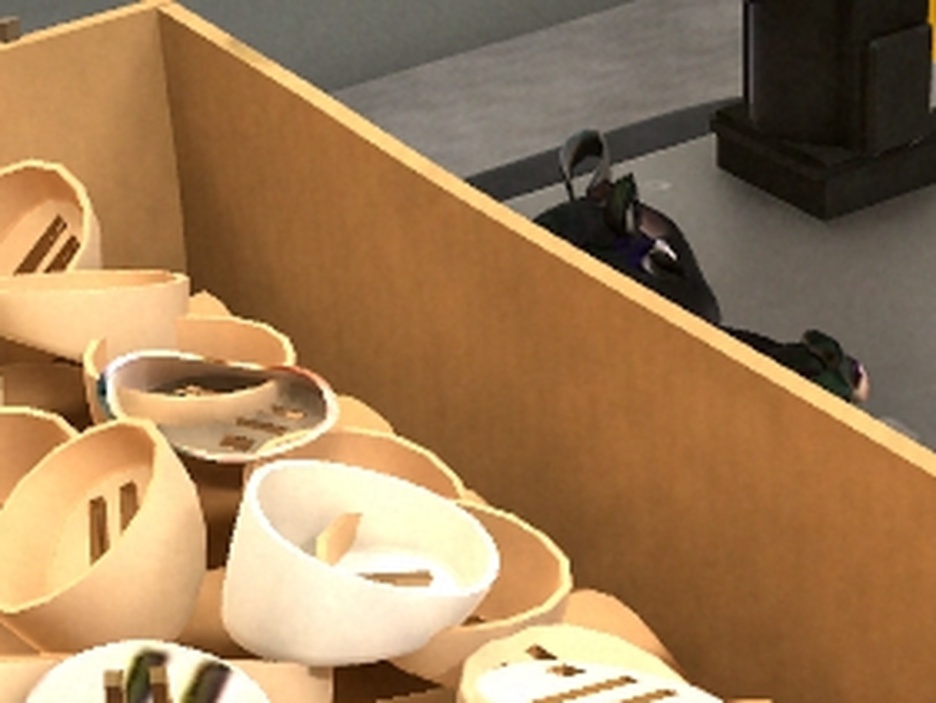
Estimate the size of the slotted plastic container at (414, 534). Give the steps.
Real size ≈ 5.6 cm
Edge pixels: (230, 547), (482, 597)
Size in the image = sqrt((482 - 230)^2 + (597 - 547)^2) = 257 px
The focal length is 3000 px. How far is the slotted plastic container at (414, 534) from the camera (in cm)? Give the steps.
Depth = focal length * real size / size in the image = 3000 * 5.6 / 257 = 65.4 cm
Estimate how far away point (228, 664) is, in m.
0.614
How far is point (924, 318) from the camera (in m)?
0.966
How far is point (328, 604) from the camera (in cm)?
63.9
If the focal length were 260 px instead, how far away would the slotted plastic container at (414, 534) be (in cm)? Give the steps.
Depth = focal length * real size / size in the image = 260 * 5.6 / 257 = 5.7 cm
